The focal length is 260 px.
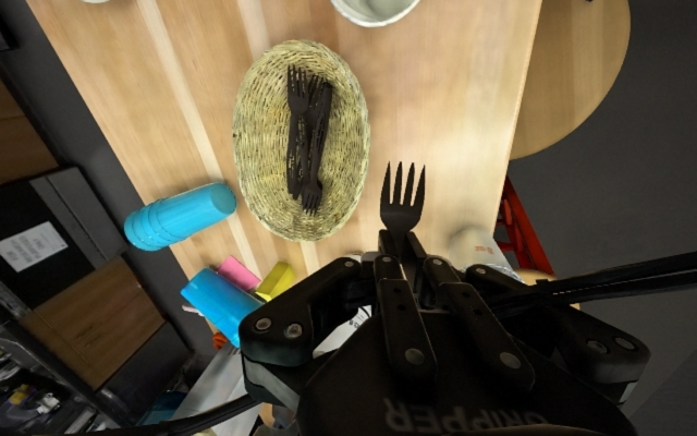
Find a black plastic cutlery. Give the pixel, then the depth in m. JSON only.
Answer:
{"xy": [312, 188], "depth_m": 0.344}

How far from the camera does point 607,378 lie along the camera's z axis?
0.075 metres

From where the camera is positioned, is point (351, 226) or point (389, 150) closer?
point (389, 150)

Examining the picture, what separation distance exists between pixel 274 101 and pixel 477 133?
232mm

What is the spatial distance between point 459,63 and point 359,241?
255 millimetres

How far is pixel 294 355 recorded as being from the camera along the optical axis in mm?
74

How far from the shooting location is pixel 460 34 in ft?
0.786

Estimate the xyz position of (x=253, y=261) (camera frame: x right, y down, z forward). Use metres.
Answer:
(-0.182, 0.082, 0.486)

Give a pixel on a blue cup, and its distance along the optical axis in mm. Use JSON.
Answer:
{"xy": [211, 205], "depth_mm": 365}

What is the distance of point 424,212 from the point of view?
344mm

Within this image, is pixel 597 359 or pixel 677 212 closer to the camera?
pixel 597 359

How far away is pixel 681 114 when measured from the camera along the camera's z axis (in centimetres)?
94.4

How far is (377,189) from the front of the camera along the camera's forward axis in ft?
1.127

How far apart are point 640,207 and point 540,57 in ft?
4.173

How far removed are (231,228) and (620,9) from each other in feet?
2.122

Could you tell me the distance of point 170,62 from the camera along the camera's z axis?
0.324 m

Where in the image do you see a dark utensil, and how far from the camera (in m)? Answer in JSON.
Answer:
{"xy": [305, 159], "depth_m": 0.321}

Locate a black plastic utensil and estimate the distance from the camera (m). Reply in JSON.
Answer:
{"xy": [406, 216], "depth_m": 0.158}

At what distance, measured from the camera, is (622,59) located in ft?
1.179

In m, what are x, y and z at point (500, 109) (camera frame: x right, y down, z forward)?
(0.156, -0.111, 0.262)
